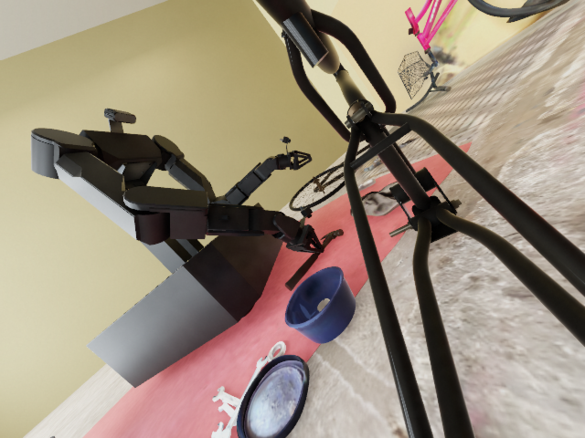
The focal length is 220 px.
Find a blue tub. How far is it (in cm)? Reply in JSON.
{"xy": [314, 286], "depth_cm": 48.2}
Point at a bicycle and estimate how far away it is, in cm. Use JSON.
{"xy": [421, 36], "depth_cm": 166.0}
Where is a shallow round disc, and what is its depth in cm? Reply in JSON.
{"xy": [268, 399], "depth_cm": 35.3}
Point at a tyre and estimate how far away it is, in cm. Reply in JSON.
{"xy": [494, 12], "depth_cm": 130.3}
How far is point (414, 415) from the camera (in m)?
0.14
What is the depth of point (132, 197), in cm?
46.2
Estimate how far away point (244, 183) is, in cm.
102.6
